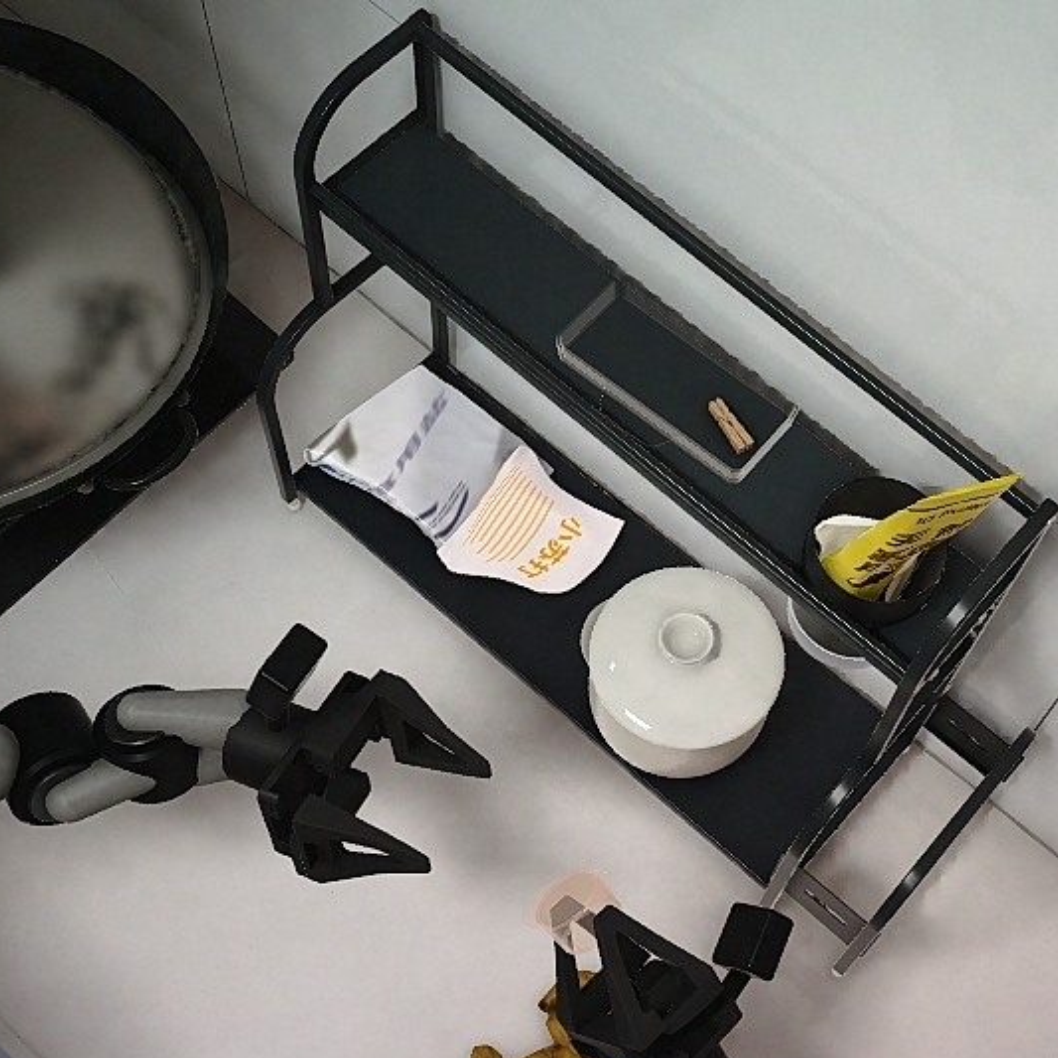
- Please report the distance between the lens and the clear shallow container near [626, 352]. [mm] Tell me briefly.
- I'd say 1107 mm.
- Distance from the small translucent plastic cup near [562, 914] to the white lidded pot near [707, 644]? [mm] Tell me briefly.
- Just about 269 mm.
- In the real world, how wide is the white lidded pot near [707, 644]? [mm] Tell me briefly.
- I'd put it at 137 mm.
